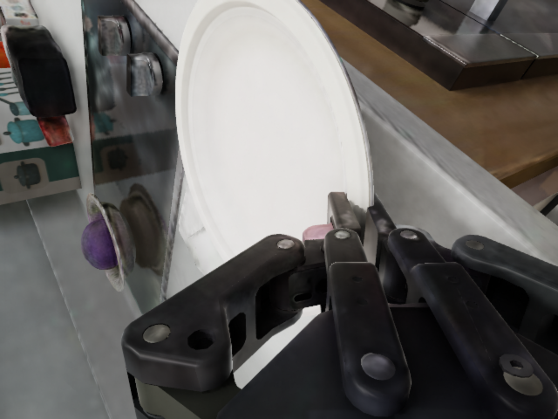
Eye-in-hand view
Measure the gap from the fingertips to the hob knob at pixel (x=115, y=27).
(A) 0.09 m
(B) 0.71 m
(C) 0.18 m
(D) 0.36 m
D
